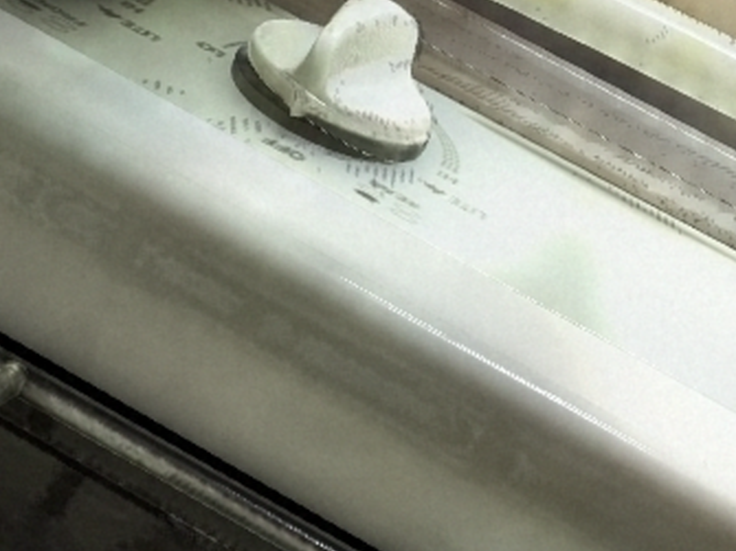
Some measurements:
is the surface at x=519, y=209 more distant from the lens than the surface at x=58, y=325
Answer: yes
At what distance from the camera does the surface at x=321, y=279 appear? Round it. Tell me briefly.
Answer: Around 21 cm.
How far does the camera sit from the surface at x=677, y=407? Round it. Answer in a sentence.
Answer: That's 23 cm.
Is the surface at x=552, y=516 more remote from the camera than the surface at x=510, y=242?
Answer: no
Estimate how far the surface at x=321, y=279 lies from the surface at x=519, y=209 in the physical scene. Round it. Tell me briefly.
Answer: 8 cm or so.
does the surface at x=396, y=519 exceed 50 cm in distance from the camera
Answer: no
Find the distance between the surface at x=510, y=242 and the surface at x=552, y=516. Round it. Answer in a sentence.
Answer: I'd say 7 cm.
How far are the surface at x=396, y=519 and the surface at x=58, y=325 from each other? Round it. Answer in a sentence.
Answer: I get 8 cm.
